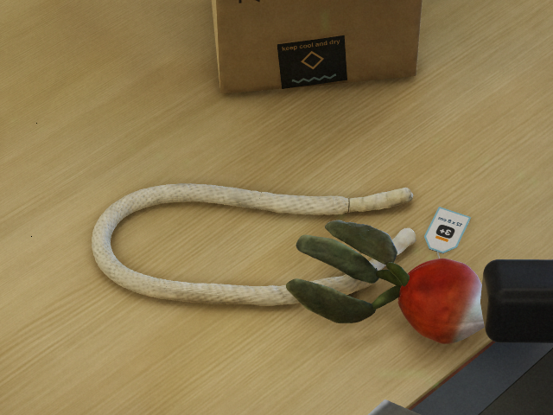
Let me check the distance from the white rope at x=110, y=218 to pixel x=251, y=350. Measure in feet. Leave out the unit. 0.7
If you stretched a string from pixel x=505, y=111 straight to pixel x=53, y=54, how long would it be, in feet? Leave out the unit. 1.6
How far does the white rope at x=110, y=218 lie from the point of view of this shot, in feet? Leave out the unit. 4.7
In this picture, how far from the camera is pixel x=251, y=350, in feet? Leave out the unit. 4.4
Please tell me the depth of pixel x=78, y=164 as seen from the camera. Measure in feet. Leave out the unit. 4.9
